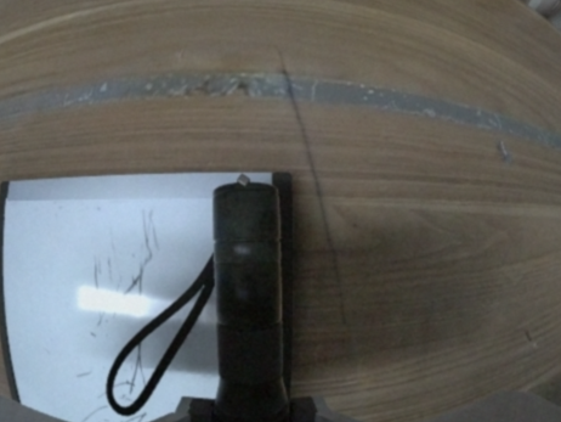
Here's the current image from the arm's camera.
Which one is farther, camera-wise: the spot at [103, 192] or the black flashlight at pixel [250, 332]? -> The spot at [103, 192]
depth of the spot at [259, 401] -> About 8.7 cm
Please report the distance between the lens and the spot at [414, 86]. -> About 19.5 cm
